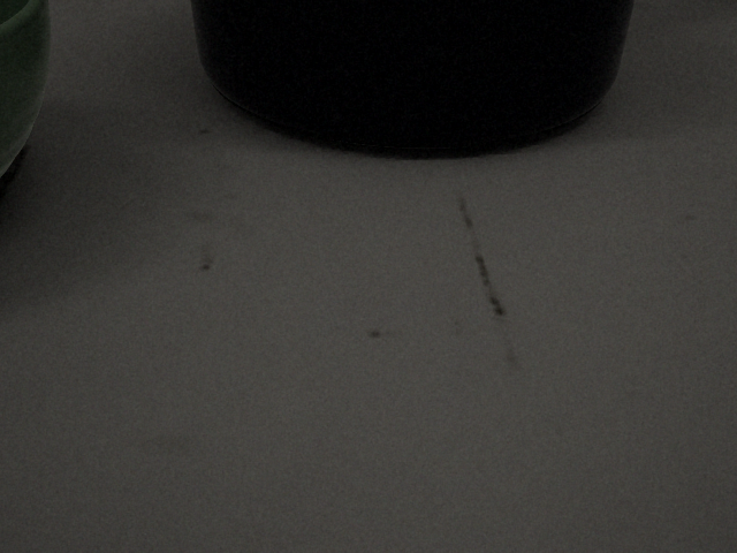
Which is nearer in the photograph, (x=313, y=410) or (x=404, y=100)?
(x=313, y=410)

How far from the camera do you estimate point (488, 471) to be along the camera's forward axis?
175mm

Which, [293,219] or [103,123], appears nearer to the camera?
[293,219]

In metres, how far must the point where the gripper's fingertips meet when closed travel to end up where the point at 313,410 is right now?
0.098

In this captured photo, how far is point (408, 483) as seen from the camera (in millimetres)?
172

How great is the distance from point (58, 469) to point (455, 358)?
8.5 centimetres

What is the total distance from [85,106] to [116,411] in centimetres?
16.0

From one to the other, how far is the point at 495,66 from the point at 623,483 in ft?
0.460

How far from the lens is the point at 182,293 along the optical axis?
223mm

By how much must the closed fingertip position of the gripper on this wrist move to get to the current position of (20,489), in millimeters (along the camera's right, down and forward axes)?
(-65, 25, 78)

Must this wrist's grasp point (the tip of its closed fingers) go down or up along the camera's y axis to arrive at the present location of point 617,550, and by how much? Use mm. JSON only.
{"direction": "down", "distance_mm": 34}

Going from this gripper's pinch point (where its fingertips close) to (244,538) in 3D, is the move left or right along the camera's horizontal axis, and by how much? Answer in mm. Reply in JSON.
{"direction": "left", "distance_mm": 22}

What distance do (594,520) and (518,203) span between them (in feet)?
0.388

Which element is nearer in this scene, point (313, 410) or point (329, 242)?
point (313, 410)

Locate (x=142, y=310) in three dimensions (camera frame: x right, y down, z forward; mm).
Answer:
(-53, 8, 217)

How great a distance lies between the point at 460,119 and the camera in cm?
27.7

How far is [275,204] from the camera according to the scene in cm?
26.0

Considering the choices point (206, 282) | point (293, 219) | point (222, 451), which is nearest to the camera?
point (222, 451)

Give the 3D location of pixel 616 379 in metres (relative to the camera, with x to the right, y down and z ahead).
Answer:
(0.054, 0.023, 0.198)

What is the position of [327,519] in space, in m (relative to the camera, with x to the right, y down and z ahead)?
(-0.007, 0.044, 0.165)

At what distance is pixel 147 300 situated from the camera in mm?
220

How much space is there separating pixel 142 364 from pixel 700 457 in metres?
0.118

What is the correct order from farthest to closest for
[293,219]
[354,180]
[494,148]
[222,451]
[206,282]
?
[494,148], [354,180], [293,219], [206,282], [222,451]

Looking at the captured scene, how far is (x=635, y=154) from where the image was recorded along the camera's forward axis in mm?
292

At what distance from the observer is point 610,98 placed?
33.1cm

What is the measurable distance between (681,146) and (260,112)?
0.452 ft

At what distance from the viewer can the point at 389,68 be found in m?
0.267
